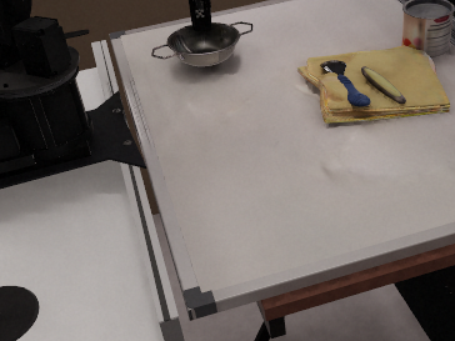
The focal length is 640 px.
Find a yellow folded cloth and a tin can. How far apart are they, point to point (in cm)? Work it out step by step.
Yellow folded cloth: at (425, 88), depth ≈ 77.7 cm
Tin can: at (424, 23), depth ≈ 82.6 cm
Gap in the image plane ≈ 9.4 cm
Depth gap = 82.6 - 77.7 = 4.9 cm
Total distance = sqrt(gap in the image plane^2 + depth gap^2) = sqrt(9.4^2 + 4.9^2) = 10.6 cm
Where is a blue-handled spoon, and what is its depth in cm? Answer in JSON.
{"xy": [353, 98], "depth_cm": 74.5}
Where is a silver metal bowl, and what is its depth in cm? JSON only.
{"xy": [188, 43], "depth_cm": 90.8}
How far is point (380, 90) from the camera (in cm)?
77.1
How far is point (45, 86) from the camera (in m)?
0.615
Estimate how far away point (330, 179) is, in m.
0.674
